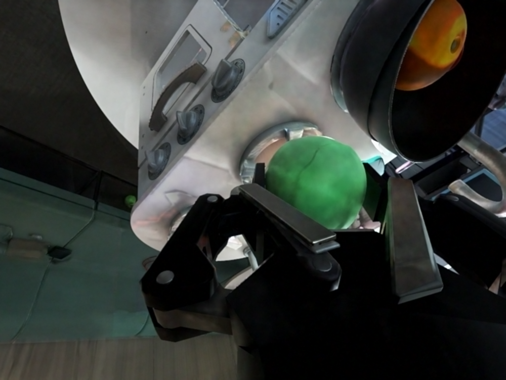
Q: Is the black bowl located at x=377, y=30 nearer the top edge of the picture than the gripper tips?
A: Yes.
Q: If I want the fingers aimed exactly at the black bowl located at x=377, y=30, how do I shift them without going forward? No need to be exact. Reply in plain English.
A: 2 inches to the right and 3 inches up to line up with the black bowl.
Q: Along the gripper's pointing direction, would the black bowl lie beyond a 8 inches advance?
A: No.
